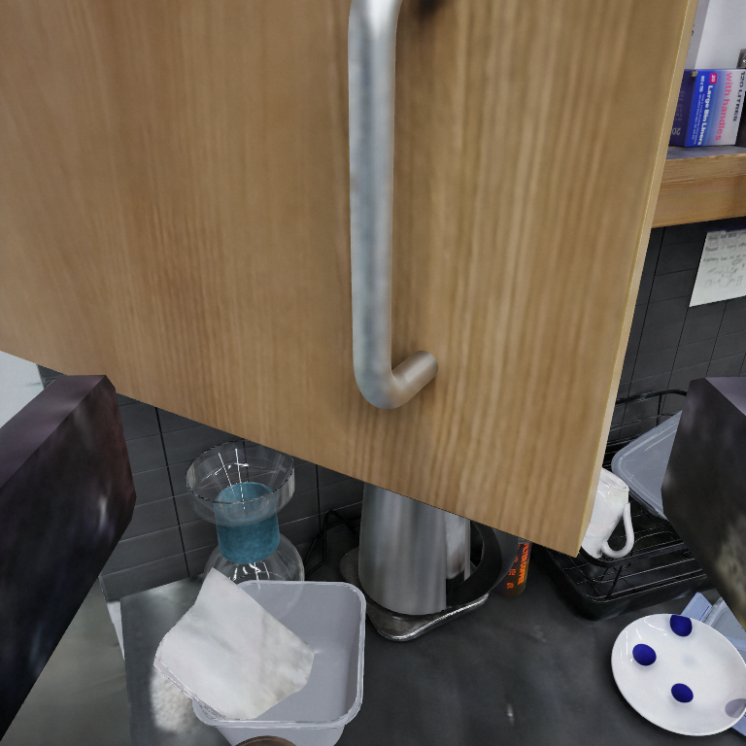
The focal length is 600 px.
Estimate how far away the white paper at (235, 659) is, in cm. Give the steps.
Physical span ≈ 13.7 cm
Edge pixels: (182, 616), (283, 699)
Apparent span = √((283 - 182)² + (699 - 616)²) = 131 px
Depth = focal length · physical span / apparent span = 600 · 13.7 / 131 = 62.7 cm
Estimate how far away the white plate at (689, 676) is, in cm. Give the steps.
Physical span ≈ 13.6 cm
Edge pixels: (678, 615), (678, 733)
Apparent span = 733 - 615 = 118 px
Depth = focal length · physical span / apparent span = 600 · 13.6 / 118 = 69.2 cm
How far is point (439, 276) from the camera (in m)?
0.163
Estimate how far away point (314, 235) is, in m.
0.179
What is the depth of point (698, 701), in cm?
65.1
